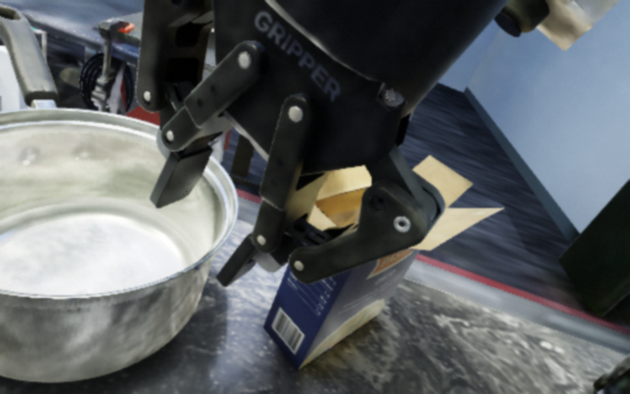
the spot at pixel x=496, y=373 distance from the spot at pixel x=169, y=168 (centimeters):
33.8
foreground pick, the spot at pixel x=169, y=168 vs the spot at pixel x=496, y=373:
spot at pixel x=169, y=168
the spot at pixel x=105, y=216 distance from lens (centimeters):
33.4
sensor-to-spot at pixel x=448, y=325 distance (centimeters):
38.7
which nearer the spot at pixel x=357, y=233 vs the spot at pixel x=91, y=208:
spot at pixel x=357, y=233
